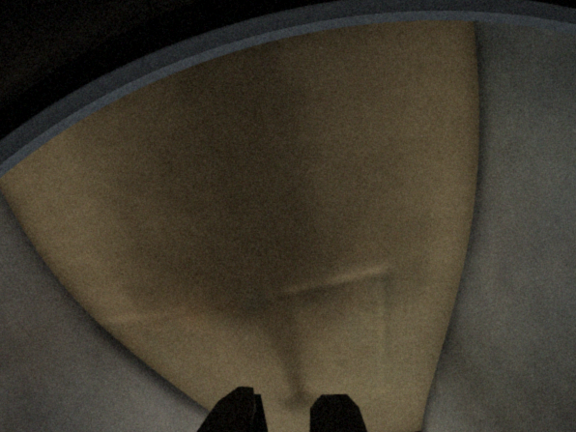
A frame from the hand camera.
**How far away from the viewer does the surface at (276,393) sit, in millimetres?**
I'd say 164 mm.

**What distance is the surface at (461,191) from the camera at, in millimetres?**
Estimated at 85 mm.

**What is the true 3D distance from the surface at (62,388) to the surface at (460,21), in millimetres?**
My estimate is 159 mm.

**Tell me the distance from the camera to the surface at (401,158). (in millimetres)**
It's 79 mm away.

